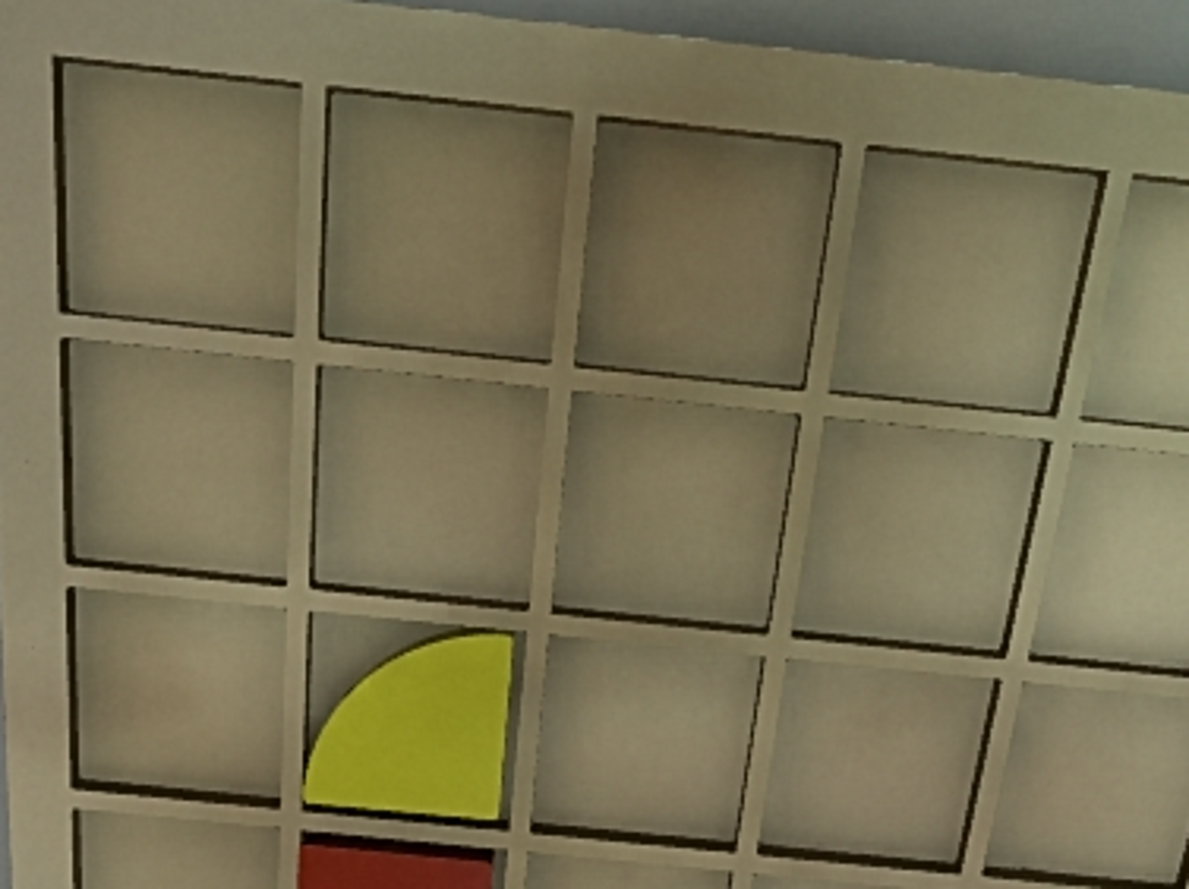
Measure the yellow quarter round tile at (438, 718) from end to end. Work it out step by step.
Actual size ≈ 2.1 cm
Edge pixels: (335, 709), (507, 725)
Size in the image = √((507 − 335)² + (725 − 709)²) = 173 px
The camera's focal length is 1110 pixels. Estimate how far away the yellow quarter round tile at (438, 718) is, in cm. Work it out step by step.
Distance from the camera = focal length × actual size ÷ size in the image = 1110 × 2.1 ÷ 173 = 13.5 cm
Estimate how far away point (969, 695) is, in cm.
13.9
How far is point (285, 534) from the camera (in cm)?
13.5
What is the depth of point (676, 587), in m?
0.136
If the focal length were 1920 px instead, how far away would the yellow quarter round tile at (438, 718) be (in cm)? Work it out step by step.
Distance from the camera = focal length × actual size ÷ size in the image = 1920 × 2.1 ÷ 173 = 23.3 cm
